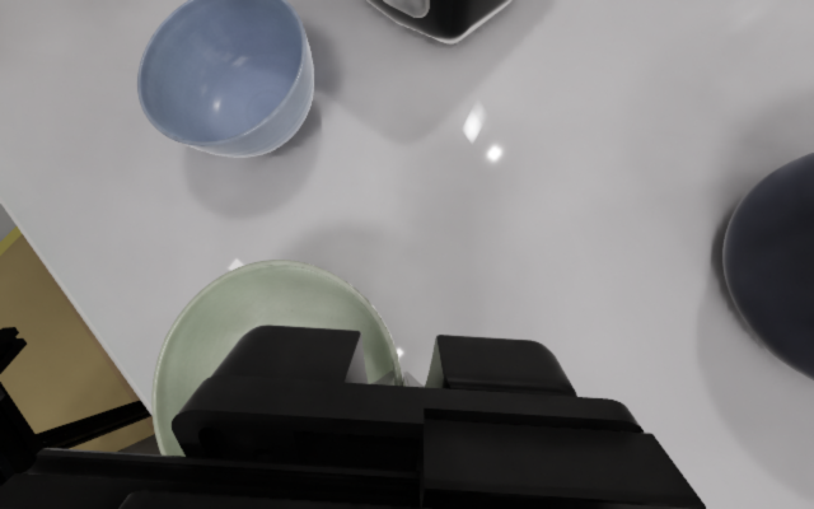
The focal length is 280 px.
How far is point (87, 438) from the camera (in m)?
0.50
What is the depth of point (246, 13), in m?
0.23
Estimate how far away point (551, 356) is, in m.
0.05
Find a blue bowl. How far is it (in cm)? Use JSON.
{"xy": [235, 92], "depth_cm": 26.0}
